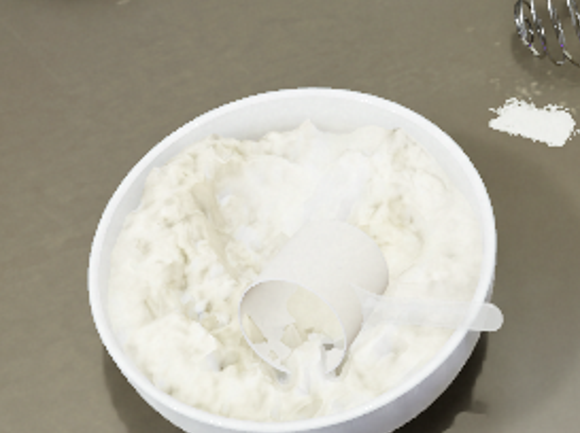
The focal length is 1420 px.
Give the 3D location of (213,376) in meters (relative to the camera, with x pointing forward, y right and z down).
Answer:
(0.555, -0.030, 0.063)

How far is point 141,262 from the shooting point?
0.589m

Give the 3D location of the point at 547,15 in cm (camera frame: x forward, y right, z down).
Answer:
(71.0, 12.3, -9.6)

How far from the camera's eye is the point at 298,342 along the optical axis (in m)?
0.573

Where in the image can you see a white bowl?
(445,368)

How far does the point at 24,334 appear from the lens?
0.654 metres

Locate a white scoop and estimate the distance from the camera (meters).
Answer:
(326, 272), 0.548 meters

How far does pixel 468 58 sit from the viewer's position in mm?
703

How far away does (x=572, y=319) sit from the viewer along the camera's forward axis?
0.614 meters

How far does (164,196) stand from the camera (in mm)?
602

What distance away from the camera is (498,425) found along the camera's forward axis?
59.1 centimetres

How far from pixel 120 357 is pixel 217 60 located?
22.0 cm

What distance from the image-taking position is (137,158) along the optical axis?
70.2cm
